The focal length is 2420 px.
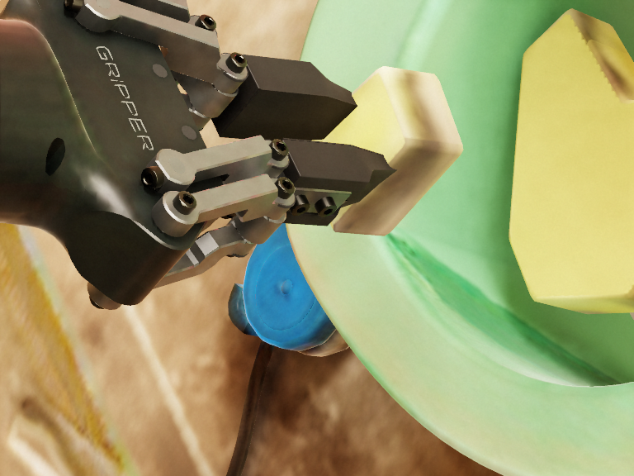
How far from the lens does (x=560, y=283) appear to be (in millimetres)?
737

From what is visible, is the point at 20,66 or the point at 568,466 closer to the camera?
the point at 20,66

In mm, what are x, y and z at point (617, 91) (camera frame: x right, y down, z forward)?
(91, -45, 735)

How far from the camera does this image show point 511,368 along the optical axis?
2.304 feet

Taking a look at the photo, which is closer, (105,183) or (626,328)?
(105,183)

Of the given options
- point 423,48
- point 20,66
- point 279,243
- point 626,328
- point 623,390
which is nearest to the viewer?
point 20,66

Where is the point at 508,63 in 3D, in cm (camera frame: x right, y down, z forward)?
(6.1, -5.5, 76.4)

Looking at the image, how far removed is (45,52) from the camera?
573mm

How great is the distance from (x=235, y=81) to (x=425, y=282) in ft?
0.412

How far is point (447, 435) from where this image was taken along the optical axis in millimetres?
707

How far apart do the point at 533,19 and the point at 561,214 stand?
65mm

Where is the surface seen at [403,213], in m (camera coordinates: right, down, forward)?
(0.024, -0.007, 0.684)

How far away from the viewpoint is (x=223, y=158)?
0.599 m

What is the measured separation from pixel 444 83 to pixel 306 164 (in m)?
0.127

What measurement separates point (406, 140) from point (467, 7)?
9.6 cm

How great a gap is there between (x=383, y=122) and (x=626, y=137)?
100 millimetres

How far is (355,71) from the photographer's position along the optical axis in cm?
74.8

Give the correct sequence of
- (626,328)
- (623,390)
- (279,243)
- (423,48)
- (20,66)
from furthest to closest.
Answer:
(279,243) → (626,328) → (423,48) → (623,390) → (20,66)

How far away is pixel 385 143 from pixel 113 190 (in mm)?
110

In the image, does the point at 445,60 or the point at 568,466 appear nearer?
the point at 568,466

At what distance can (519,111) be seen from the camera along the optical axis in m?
0.759

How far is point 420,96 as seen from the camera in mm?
671

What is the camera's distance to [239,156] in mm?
603
